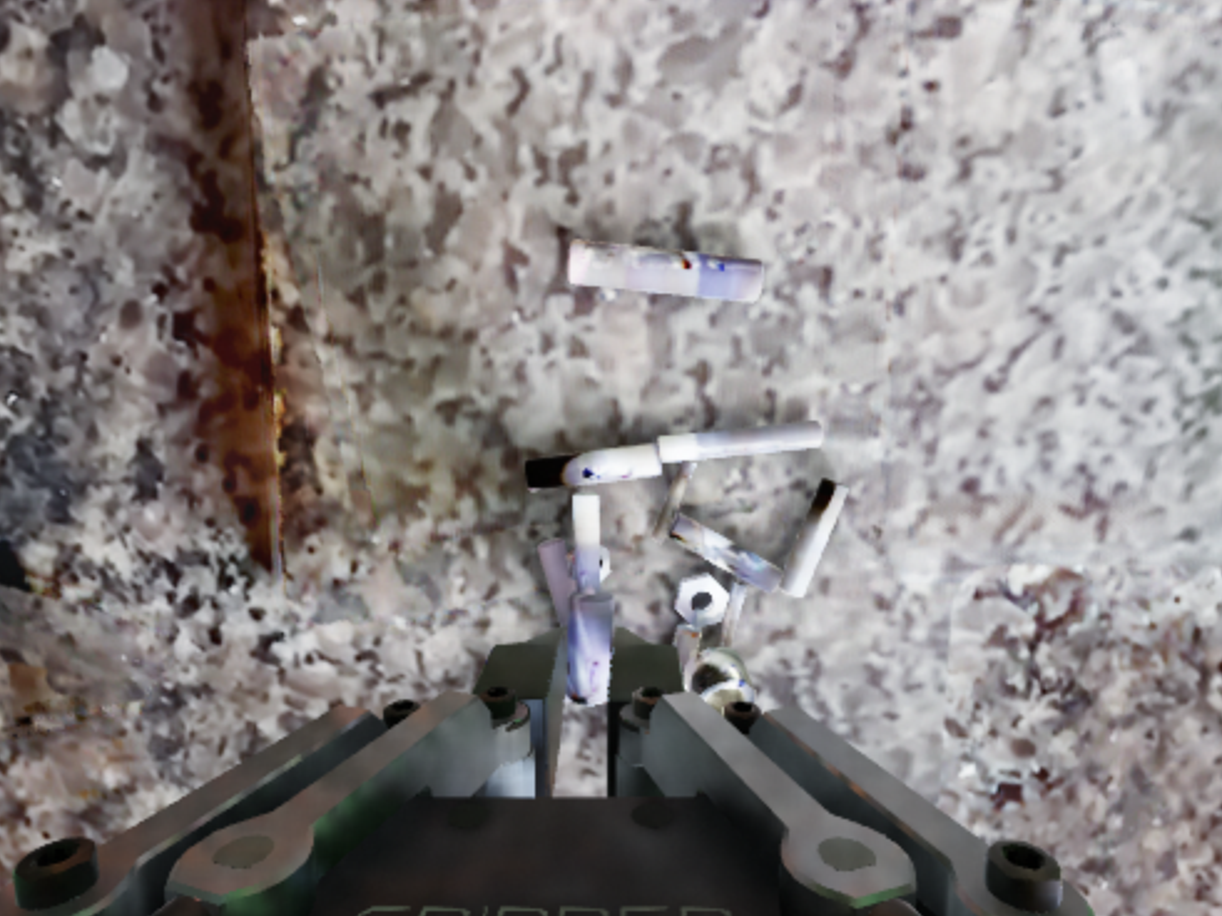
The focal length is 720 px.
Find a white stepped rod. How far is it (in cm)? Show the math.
Location: (790, 439)
Endpoints: (525, 478), (820, 428)
Apparent size = sqrt((820 - 525)^2 + (478 - 428)^2) = 299 px
Physical size: about 7.2 cm
Depth = focal length * physical size / apparent size = 720 * 7.2 / 299 = 17.3 cm
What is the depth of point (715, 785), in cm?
7.9
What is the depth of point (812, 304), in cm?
17.6
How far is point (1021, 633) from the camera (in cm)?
18.8
